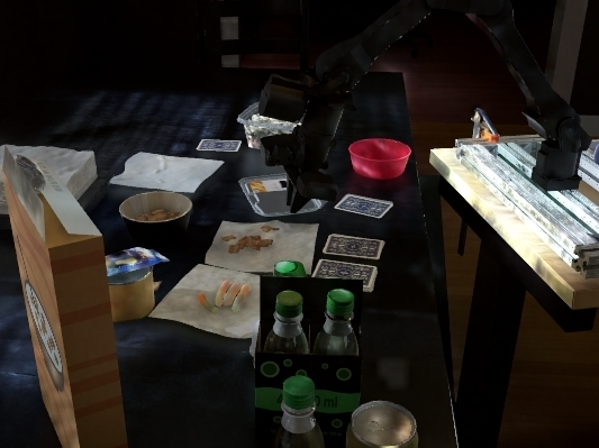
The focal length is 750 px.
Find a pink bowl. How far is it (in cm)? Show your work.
Location: (368, 155)
Opposite edges: (351, 158), (407, 158)
Size in the image = 407 - 351 = 56 px
Physical size ≈ 10.6 cm
Depth = focal length · physical size / size in the image = 750 · 10.6 / 56 = 142.0 cm
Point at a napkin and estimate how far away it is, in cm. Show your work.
Location: (299, 243)
Opposite edges: (212, 244), (314, 247)
Size in the image = √((314 - 212)² + (247 - 244)²) = 102 px
Physical size ≈ 16.3 cm
Depth = focal length · physical size / size in the image = 750 · 16.3 / 102 = 119.9 cm
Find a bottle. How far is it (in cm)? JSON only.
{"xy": [301, 400], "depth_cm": 62.1}
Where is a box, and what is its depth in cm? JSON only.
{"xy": [88, 366], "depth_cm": 64.5}
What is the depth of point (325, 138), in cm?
119.9
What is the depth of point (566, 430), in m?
1.881
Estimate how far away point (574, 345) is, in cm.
220.4
